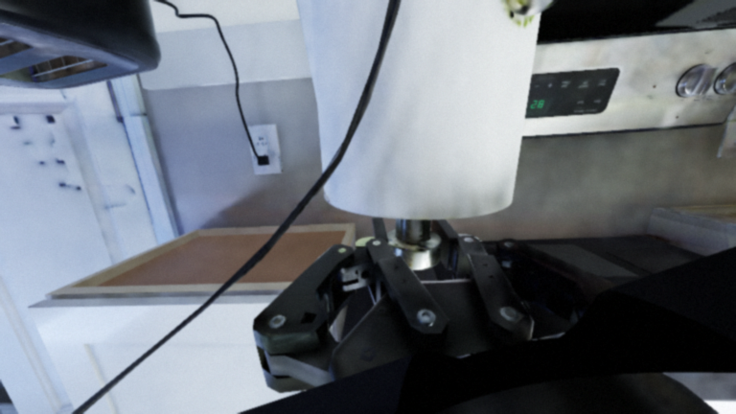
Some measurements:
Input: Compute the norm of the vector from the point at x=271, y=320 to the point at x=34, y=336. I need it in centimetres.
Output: 113.1 cm
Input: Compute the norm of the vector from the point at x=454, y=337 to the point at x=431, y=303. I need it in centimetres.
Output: 1.1 cm
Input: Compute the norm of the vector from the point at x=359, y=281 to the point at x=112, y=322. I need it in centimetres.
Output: 45.9 cm
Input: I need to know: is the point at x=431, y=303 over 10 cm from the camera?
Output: no
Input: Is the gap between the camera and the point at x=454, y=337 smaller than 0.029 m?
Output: no
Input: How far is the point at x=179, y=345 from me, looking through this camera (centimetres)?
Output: 36.0 cm
